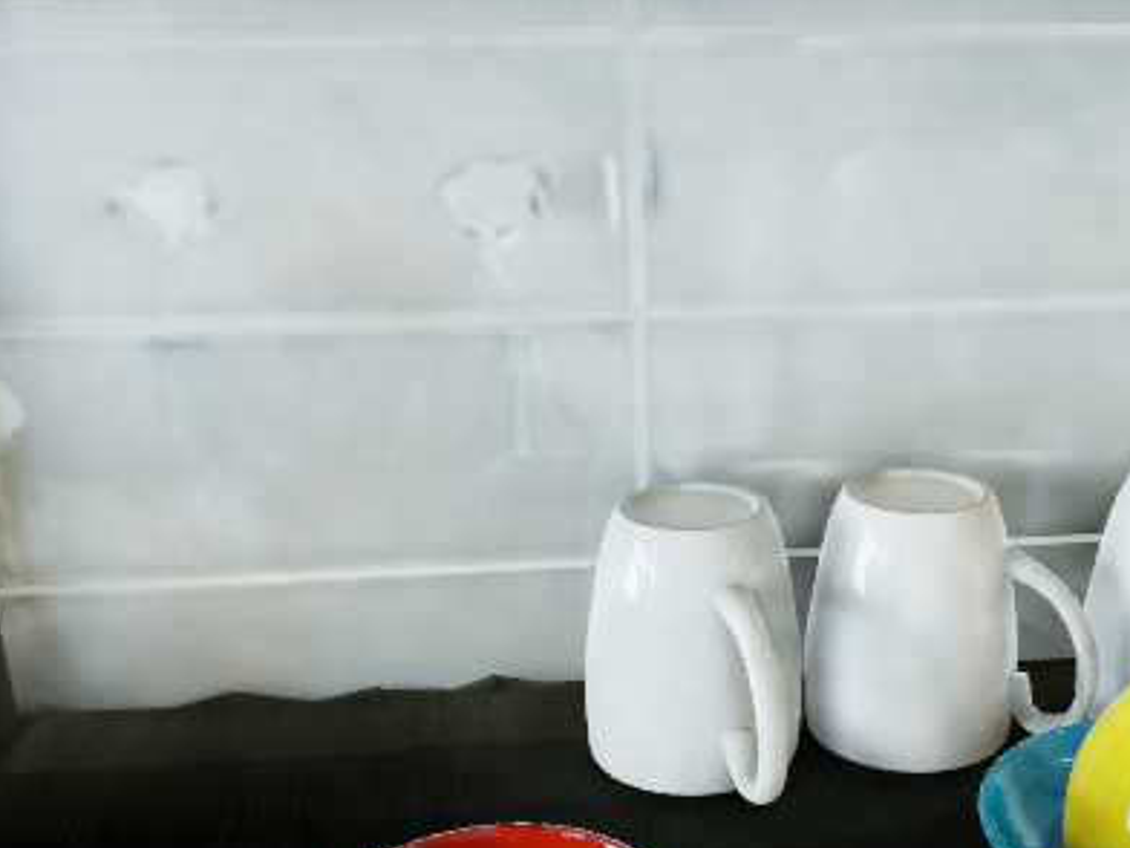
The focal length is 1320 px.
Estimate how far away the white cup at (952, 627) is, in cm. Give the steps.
True size ≈ 11.6 cm
Opposite edges: (952, 473), (952, 770)
Size in the image = 770 − 473 = 297 px
Distance = focal length × true size / size in the image = 1320 × 11.6 / 297 = 51.6 cm
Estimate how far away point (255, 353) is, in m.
0.52
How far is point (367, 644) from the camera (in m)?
0.56
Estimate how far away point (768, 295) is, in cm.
52.9
